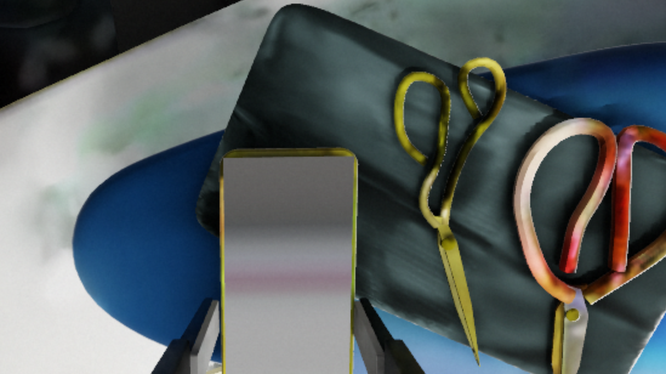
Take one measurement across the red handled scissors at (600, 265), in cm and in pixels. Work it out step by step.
Physical span ≈ 7.0 cm
Edge pixels: (527, 265), (653, 265)
Span in the image = 653 - 527 = 126 px
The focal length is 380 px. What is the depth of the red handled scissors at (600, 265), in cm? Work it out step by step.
Distance from the camera = focal length × physical span / span in the image = 380 × 7.0 / 126 = 21.1 cm
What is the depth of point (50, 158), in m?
0.36
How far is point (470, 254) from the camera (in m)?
0.23
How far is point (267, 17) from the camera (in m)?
0.35
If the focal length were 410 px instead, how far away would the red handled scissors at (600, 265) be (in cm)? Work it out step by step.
Distance from the camera = focal length × physical span / span in the image = 410 × 7.0 / 126 = 22.8 cm
